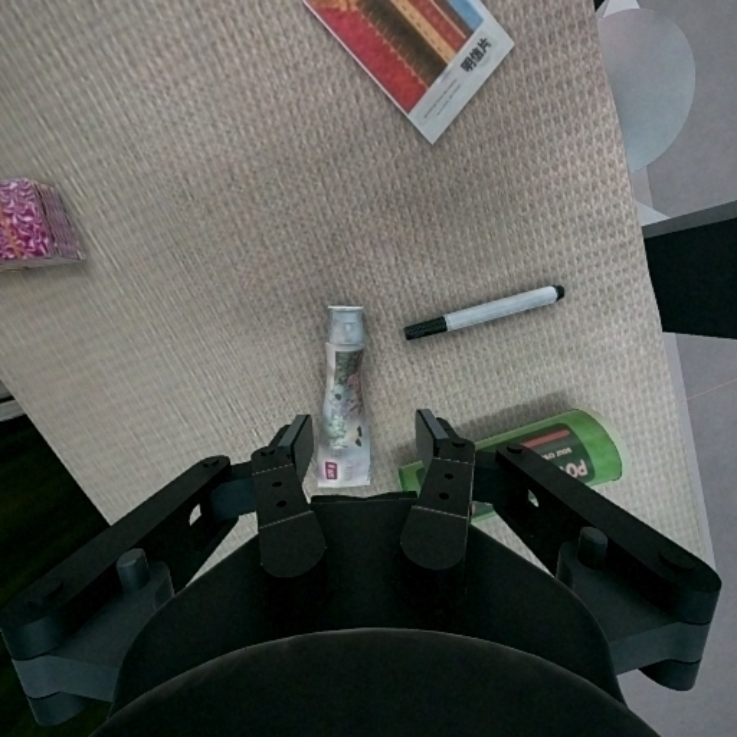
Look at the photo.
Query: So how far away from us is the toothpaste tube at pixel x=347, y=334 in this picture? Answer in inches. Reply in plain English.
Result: Approximately 9.5 inches.
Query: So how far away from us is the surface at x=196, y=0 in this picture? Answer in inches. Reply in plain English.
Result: Approximately 8.7 inches.
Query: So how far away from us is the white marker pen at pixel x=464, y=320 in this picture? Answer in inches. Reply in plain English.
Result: Approximately 10.3 inches.
